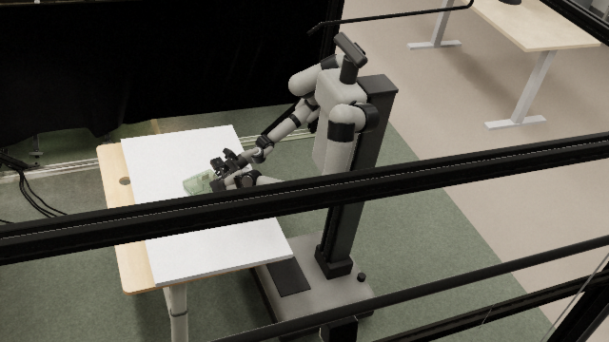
From where this photo was taken, how far away is the spot at (185, 60)? (Unit: m)
Maybe 3.21 m.
Given 2 m, is the spot at (136, 229) nearer the camera than that? Yes or no?
Yes.
How do the spot at (55, 94) and the spot at (334, 261) compare, which is closer to the camera?
The spot at (334, 261), I think.
The spot at (382, 318) or the spot at (130, 71): which one is nearer the camera?
The spot at (382, 318).
Guess how far the spot at (1, 202) is from the lens. (Unit: m)
2.89 m or so.
Tell me the distance between the spot at (130, 71) and the spot at (55, 94). (Unit: m)
About 0.42 m.
